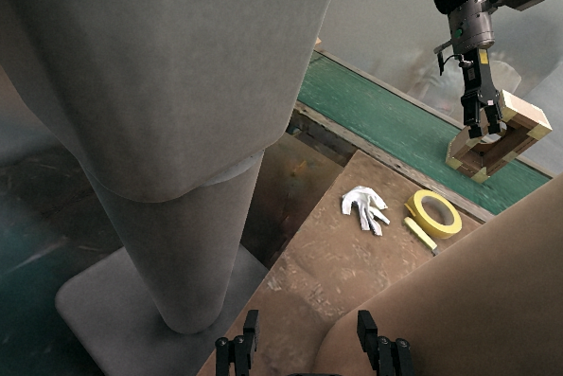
| the white glove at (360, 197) lateral offset from jaws | right by 13 centimeters |
| lateral correction for the utility knife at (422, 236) | right |
| point (279, 134) fingertip range | 16 centimeters |
| the utility knife distance along gripper axis | 30 centimeters |
| fingertips → point (378, 250) | 30 centimeters |
| jaw tip to point (208, 245) distance | 15 centimeters |
